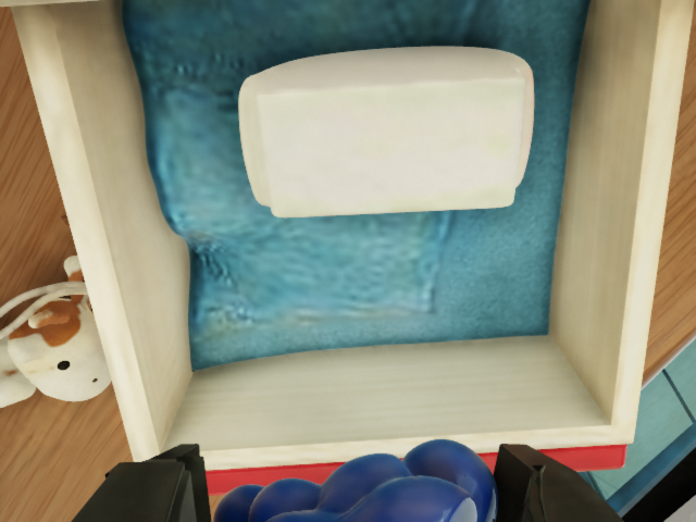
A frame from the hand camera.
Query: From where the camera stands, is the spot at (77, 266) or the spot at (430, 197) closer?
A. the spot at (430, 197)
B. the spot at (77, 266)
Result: A.
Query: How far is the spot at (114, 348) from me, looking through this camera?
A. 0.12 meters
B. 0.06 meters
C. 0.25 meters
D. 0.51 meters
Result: A.
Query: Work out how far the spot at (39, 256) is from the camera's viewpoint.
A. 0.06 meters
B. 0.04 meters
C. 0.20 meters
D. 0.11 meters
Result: C.
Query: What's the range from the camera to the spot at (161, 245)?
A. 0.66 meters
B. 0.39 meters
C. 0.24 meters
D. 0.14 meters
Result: D.
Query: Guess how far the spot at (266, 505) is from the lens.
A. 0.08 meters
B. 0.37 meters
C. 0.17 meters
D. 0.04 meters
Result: A.
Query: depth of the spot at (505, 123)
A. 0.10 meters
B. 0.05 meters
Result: A.
